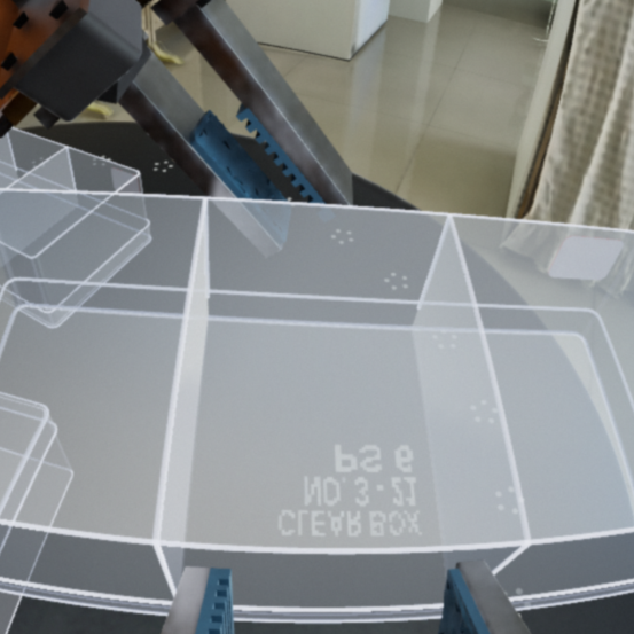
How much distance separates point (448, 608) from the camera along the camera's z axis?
4.29 inches

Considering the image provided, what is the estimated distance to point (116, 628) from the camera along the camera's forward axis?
22.3 cm

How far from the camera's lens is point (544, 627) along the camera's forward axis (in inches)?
9.26

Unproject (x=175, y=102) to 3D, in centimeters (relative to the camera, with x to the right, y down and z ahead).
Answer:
(-4.0, -6.0, 15.9)

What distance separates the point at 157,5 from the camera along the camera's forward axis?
0.124 metres

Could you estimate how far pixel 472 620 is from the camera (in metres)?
0.094

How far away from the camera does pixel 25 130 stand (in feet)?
1.604

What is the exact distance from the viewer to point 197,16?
132mm

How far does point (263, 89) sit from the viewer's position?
0.145 metres

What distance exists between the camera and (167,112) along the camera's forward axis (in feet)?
0.500

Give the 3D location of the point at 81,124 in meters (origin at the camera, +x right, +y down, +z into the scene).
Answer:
(-0.213, -0.173, 0.499)
